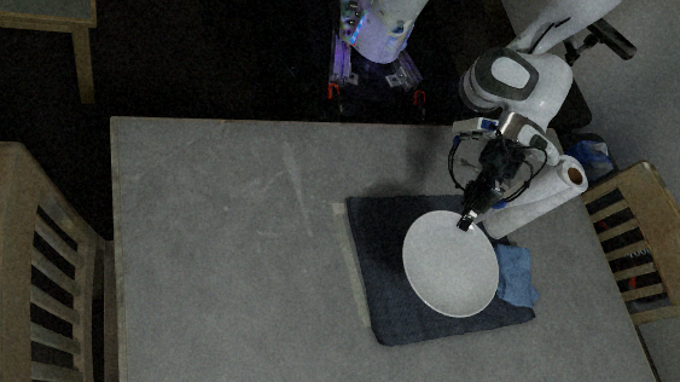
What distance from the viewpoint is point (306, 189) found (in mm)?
1113

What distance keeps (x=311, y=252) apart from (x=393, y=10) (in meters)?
0.584

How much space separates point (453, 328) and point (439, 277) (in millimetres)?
248

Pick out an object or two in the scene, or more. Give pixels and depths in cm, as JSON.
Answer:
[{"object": "chair", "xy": [6, 208], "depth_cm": 76.0}, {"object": "white plate", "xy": [436, 266], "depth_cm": 89.9}]

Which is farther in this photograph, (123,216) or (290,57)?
(290,57)

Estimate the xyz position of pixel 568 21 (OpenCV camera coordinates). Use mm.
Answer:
(429, -318, 944)

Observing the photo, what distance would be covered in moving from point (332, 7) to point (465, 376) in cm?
95.6

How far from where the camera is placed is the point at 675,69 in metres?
1.983

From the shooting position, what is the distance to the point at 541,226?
1319 mm

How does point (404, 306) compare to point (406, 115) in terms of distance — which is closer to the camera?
point (404, 306)

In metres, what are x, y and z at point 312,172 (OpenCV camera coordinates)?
(-0.063, -0.042, 1.138)

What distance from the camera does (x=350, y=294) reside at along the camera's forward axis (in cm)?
104.3

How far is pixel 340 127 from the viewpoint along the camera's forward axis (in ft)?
4.007

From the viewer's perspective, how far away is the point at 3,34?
182.9 cm

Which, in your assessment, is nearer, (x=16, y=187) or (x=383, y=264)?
(x=16, y=187)

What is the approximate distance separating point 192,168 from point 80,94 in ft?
3.264

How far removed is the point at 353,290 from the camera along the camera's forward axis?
1048 mm

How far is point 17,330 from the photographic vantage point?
73.5 cm
